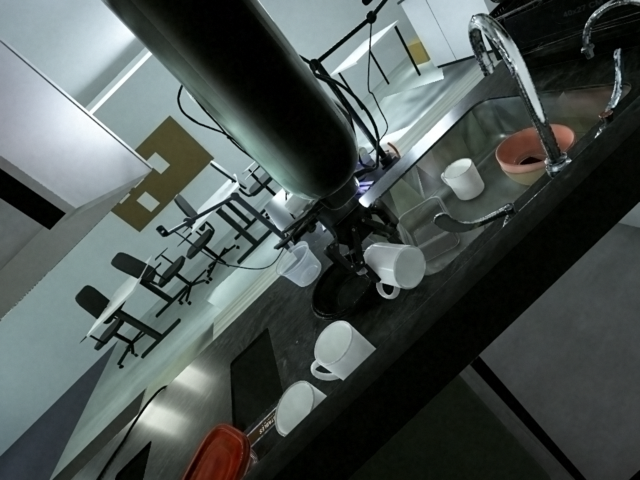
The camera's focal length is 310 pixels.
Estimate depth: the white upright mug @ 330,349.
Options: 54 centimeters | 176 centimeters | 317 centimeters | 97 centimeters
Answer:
54 centimeters
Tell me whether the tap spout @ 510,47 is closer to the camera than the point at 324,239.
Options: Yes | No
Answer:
Yes
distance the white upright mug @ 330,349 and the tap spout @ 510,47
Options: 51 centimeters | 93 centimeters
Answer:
51 centimeters
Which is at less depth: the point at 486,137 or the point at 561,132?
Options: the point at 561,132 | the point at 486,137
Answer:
the point at 561,132
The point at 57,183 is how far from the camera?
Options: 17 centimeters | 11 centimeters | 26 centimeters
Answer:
26 centimeters
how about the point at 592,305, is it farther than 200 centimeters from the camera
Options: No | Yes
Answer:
No
